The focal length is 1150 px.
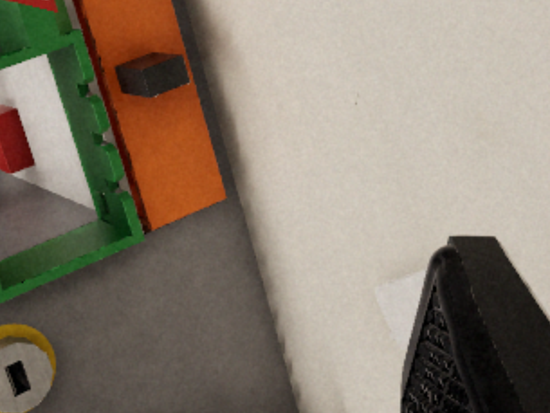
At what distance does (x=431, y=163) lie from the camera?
323 millimetres

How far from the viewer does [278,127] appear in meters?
0.39

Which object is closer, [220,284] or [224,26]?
[224,26]

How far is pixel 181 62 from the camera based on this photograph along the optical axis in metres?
0.38

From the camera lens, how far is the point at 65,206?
457 millimetres

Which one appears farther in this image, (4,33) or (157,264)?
(157,264)

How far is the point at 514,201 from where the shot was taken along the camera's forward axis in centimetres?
29.8

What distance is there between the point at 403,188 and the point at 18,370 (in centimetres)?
15.0

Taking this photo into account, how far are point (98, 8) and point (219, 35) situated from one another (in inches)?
1.70

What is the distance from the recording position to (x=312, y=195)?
38.8 cm

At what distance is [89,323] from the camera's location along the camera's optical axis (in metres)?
0.41

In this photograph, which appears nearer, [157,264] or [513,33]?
[513,33]

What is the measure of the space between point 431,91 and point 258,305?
16.0 cm

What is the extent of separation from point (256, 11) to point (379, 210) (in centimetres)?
7.6

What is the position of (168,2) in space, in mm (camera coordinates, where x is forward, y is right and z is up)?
(403, -37, 72)

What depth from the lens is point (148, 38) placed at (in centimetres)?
40.1

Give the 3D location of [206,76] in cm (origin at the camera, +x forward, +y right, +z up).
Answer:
(42.3, -2.5, 4.8)
